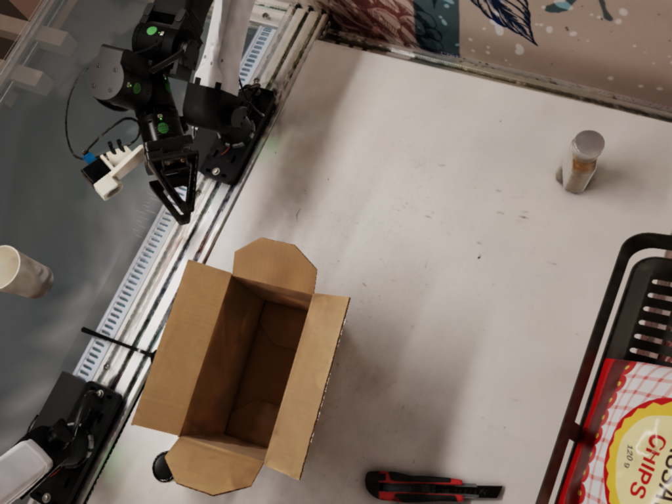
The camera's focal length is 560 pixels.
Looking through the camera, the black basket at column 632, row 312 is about 534 mm away.
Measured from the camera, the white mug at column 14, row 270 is 1031 mm away.
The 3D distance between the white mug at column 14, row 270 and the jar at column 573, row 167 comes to 986 mm.
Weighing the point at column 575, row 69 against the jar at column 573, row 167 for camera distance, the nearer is the jar at column 573, row 167.
